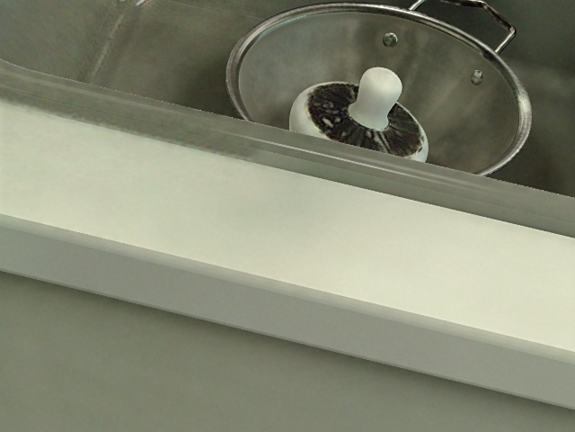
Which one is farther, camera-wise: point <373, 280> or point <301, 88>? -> point <301, 88>
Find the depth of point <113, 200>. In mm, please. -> approximately 493 millimetres
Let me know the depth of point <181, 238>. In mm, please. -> approximately 485 millimetres
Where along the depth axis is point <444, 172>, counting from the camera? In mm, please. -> approximately 515 millimetres
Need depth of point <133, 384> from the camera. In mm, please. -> approximately 520 millimetres
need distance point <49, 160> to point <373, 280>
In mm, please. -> approximately 92 millimetres
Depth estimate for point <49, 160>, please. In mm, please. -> approximately 501 millimetres
